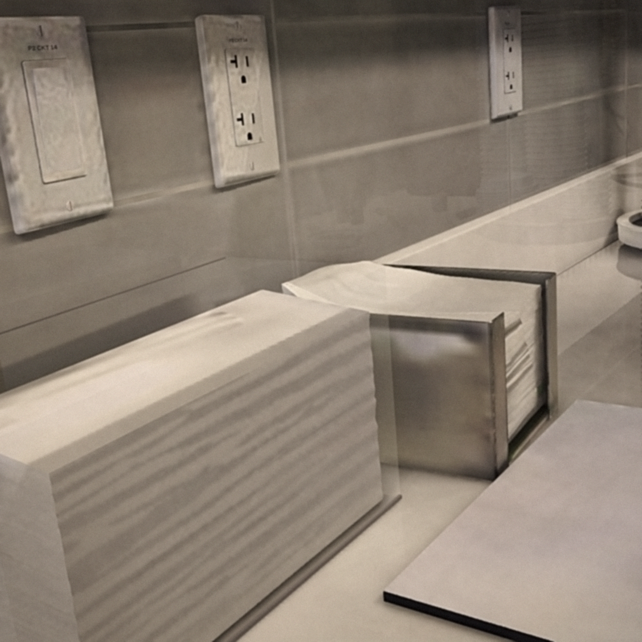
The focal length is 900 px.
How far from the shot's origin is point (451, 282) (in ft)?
2.310

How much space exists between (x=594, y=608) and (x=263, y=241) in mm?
359

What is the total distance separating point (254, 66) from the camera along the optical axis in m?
0.648

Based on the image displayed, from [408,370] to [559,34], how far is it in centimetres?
65.7

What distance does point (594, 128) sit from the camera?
1.219 meters

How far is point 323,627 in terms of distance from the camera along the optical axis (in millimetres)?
464

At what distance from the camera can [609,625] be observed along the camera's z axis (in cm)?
43.4

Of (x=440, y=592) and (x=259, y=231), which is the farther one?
(x=259, y=231)

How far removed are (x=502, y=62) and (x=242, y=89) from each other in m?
0.422

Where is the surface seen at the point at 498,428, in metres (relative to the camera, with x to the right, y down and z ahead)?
(0.117, 0.071, 0.597)

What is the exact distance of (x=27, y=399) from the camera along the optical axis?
0.429m

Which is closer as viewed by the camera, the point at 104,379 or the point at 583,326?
the point at 104,379

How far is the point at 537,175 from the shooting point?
1082 millimetres

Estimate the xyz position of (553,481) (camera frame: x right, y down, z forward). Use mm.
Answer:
(150, 103, 582)

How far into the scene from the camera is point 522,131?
103.7 centimetres

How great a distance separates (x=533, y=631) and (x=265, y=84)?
1.376 ft

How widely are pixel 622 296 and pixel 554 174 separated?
0.655ft

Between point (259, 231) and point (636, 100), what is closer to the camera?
point (259, 231)

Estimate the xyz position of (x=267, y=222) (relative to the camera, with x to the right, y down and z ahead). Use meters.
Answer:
(-0.041, -0.075, 0.687)

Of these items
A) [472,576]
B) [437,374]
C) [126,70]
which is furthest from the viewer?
[437,374]

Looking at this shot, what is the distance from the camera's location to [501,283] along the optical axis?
2.264 feet

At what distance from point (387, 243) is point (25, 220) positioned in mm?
395

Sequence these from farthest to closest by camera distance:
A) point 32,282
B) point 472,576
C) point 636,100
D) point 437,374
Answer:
point 636,100 → point 437,374 → point 32,282 → point 472,576
